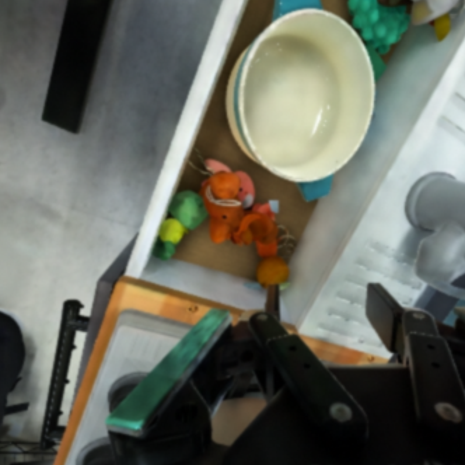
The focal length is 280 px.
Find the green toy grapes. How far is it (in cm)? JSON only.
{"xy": [378, 31], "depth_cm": 24.9}
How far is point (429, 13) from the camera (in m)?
0.21
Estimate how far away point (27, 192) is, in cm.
68.2
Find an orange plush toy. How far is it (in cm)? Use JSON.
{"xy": [248, 226], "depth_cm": 24.8}
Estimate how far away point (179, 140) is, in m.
0.20
